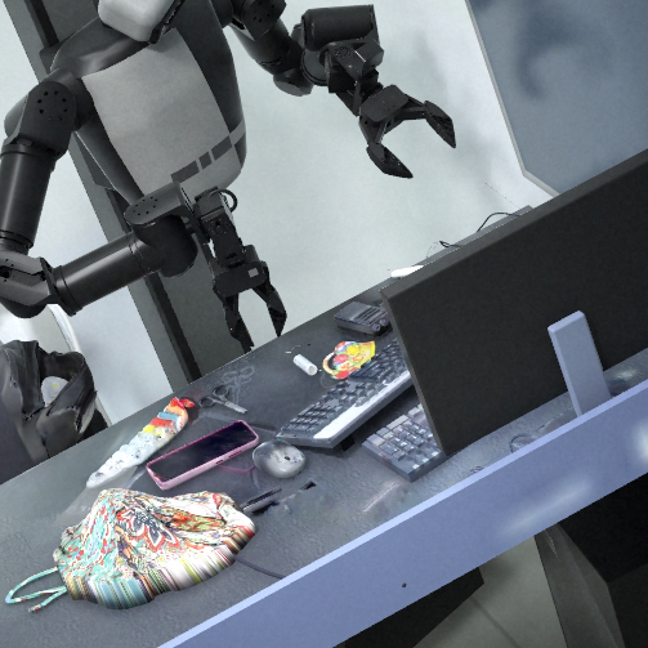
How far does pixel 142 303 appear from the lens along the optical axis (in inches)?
188.45

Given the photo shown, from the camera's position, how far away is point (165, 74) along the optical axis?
433.6cm

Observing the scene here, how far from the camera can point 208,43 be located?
4.394 meters

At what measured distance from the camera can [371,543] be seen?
12.154 ft

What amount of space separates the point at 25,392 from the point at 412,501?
0.866m

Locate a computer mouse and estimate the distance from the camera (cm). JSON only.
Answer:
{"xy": [278, 455], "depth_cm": 410.5}

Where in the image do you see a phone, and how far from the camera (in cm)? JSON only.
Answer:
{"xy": [223, 445], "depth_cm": 421.5}

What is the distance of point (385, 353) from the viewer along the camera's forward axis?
4.263 meters

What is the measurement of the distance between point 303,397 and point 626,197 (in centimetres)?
79.3

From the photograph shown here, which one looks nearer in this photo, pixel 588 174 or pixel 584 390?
pixel 584 390

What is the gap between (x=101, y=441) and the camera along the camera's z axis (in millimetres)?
4376

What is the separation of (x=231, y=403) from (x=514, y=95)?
2.276 feet

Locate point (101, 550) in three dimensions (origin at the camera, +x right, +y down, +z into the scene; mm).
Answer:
(-342, 348, 3988)

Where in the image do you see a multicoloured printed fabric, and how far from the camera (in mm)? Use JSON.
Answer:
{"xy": [120, 546], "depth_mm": 3972}

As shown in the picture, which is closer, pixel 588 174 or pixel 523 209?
pixel 588 174

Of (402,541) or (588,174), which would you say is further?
(588,174)

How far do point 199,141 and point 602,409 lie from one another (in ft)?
3.226

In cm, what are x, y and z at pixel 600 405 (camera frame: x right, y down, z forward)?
(40.4, 11.8, 379.4)

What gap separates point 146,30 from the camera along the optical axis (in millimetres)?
4225

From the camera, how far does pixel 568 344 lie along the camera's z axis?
12.297ft
